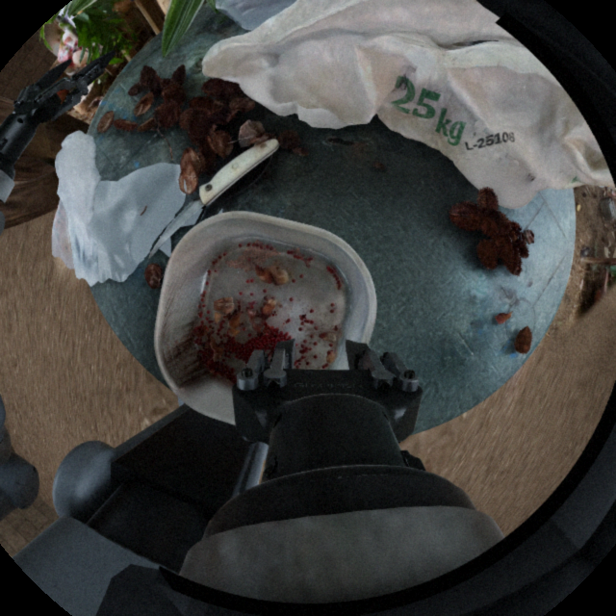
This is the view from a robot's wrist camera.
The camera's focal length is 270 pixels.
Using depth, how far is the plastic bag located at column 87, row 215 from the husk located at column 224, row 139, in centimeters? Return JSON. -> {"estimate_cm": 20.7}
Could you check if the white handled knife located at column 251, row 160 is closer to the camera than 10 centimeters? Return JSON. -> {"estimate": false}
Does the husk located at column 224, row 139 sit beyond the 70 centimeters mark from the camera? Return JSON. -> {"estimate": false}
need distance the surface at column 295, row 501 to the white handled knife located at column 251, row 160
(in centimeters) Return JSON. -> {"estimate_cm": 33.7}
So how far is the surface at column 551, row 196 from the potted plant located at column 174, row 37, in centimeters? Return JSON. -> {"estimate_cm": 71.7}
